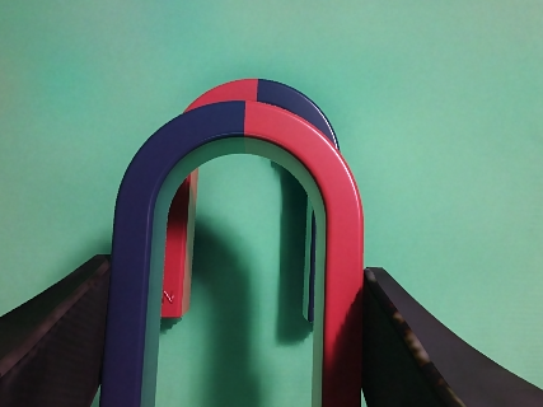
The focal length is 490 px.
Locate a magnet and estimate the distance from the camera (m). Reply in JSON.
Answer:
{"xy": [206, 126], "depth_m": 0.115}

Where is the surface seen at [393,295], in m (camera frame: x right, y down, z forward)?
(0.026, 0.019, 0.101)

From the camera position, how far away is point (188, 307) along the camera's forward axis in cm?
17.1

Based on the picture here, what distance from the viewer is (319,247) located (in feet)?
0.404

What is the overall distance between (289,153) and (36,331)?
0.065 m

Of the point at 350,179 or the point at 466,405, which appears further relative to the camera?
the point at 350,179

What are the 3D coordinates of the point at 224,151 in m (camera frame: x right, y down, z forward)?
(-0.013, -0.014, 0.130)

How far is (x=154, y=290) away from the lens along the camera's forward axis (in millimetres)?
118

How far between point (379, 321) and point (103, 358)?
0.061 m

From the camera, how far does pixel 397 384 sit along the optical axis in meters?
0.088

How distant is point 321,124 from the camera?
161 mm

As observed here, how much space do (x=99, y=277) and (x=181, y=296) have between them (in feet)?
0.172

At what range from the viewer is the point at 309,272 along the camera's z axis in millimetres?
157

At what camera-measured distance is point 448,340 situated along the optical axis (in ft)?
0.281

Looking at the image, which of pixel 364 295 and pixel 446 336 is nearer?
pixel 446 336

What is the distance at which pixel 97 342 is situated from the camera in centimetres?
10.6

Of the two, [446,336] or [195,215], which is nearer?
[446,336]

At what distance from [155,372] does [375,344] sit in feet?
0.190
